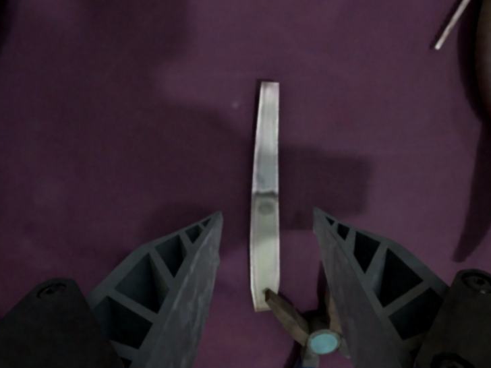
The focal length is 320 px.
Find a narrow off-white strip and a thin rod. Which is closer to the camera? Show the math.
Narrow off-white strip: at (266, 262), depth ≈ 14.2 cm
Thin rod: at (454, 19), depth ≈ 10.8 cm
Depths: 10.8 < 14.2
Closer: thin rod
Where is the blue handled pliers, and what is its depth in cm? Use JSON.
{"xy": [321, 338], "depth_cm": 14.9}
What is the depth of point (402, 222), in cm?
14.3
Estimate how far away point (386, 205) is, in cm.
13.9
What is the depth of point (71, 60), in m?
0.11
